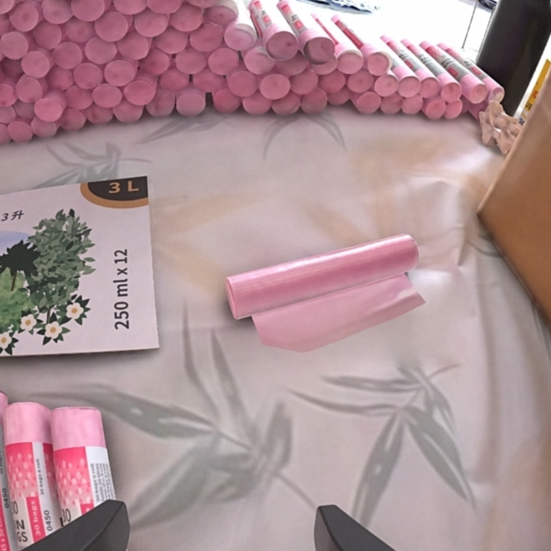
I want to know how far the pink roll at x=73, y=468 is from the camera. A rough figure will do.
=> about 13 cm
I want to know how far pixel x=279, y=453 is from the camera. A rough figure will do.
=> about 18 cm
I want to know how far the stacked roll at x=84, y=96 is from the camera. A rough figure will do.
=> about 28 cm
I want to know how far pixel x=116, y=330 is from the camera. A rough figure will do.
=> about 20 cm
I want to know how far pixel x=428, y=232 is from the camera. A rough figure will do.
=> about 27 cm
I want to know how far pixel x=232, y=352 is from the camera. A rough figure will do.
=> about 20 cm
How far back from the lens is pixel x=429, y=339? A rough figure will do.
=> about 22 cm
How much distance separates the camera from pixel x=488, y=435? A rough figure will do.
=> about 18 cm
